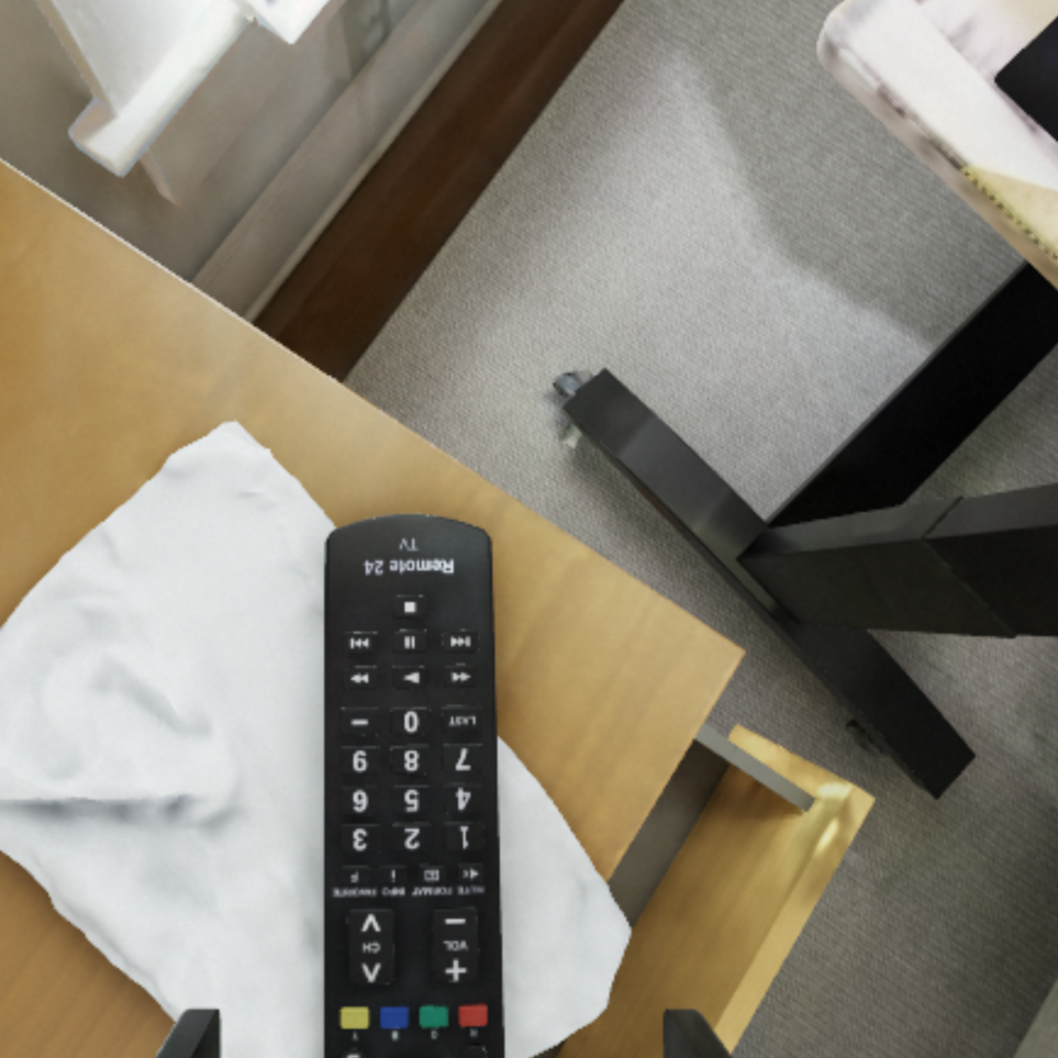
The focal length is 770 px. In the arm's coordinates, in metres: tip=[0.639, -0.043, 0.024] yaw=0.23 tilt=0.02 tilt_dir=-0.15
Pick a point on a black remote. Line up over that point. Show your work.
Black remote: pixel (437, 932)
Spot straight below the gripper: (432, 895)
Error right in the picture ≈ 0.001 m
Error up in the picture ≈ -0.009 m
Picture right, in the arm's axes = (cos(yaw), sin(yaw)) = (cos(0.23), sin(0.23)) = (0.974, 0.228)
Picture up, in the arm's axes = (-sin(yaw), cos(yaw)) = (-0.228, 0.974)
Move = error right × picture right + error up × picture up = 0.001 × (0.974, 0.228) + (-0.009) × (-0.228, 0.974) = (0.003, -0.009) m
Target = tip + move = (0.639, -0.043) + (0.003, -0.009) = (0.642, -0.052) m
Distance to move = √(0.003² + (-0.009)²) = 0.009 m
Lined up already (within 0.02 m)? 0.009 < 0.02, so yes
